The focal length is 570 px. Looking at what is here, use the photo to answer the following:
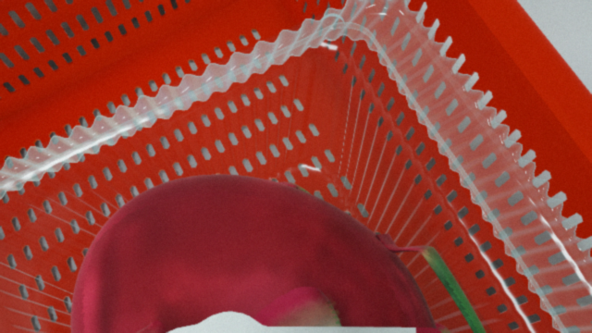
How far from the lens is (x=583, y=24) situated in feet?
0.922

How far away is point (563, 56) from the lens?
0.275 meters

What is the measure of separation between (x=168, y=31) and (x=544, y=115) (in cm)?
18.0

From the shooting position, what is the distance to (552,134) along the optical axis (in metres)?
0.159

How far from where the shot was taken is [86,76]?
0.266m

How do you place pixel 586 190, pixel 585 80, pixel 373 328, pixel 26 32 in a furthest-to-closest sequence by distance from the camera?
pixel 585 80, pixel 26 32, pixel 586 190, pixel 373 328

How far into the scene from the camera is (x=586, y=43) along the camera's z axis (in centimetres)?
27.8

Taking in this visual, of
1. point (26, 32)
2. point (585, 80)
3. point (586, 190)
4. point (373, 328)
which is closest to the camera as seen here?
point (373, 328)

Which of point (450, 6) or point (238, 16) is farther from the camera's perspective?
point (238, 16)

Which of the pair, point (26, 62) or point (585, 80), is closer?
point (26, 62)

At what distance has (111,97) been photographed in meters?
0.264

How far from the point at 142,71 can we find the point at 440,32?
0.145 metres

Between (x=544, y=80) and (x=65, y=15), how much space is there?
0.619 ft

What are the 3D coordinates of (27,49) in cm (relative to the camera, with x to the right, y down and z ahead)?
(-11.4, -5.0, 24.1)

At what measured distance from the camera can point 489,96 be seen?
0.269 meters

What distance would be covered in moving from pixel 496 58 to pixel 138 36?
0.552 feet

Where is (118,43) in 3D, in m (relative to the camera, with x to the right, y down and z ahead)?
(-0.082, -0.057, 0.264)

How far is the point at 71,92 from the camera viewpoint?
26.4cm

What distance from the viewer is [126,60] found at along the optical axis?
27.0cm

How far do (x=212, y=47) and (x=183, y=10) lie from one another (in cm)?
2.2

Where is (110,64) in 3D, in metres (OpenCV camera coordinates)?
(-0.088, -0.048, 0.268)

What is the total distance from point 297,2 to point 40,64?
4.67 inches

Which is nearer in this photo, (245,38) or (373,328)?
(373,328)
